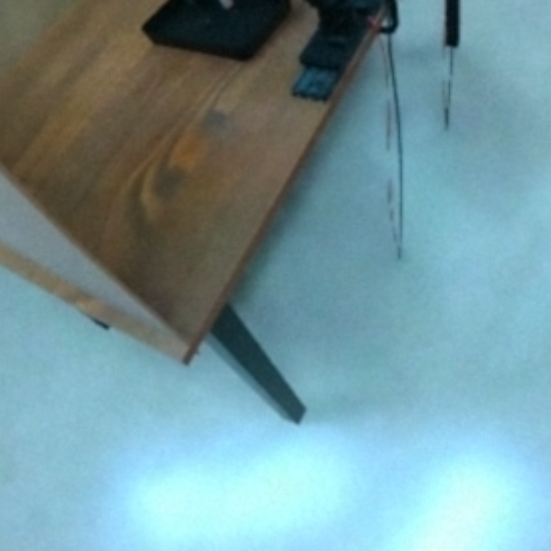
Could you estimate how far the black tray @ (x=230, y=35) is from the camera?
35.6 inches
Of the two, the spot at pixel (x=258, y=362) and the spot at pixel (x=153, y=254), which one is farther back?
the spot at pixel (x=258, y=362)
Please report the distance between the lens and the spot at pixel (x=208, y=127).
32.1 inches
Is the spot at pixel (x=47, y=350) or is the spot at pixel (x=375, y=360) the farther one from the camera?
the spot at pixel (x=47, y=350)
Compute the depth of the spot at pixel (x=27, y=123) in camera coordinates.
37.2 inches
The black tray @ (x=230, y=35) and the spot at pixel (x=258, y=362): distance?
23.7 inches
